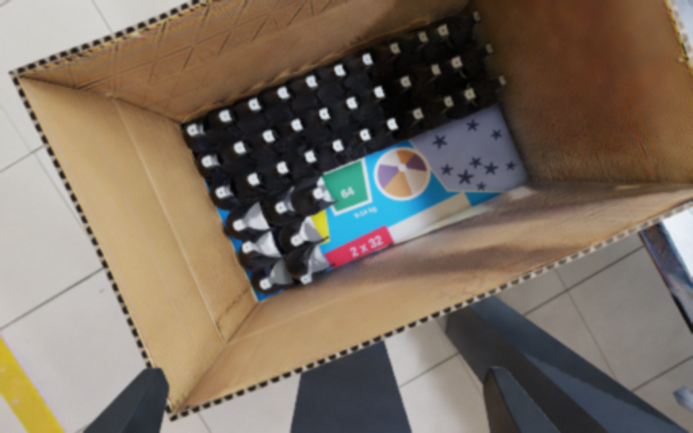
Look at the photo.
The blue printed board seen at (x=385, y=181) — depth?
I'd estimate 592 mm.
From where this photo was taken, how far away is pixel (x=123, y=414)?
Depth: 94 mm.
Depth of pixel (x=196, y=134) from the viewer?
It's 535 mm away.
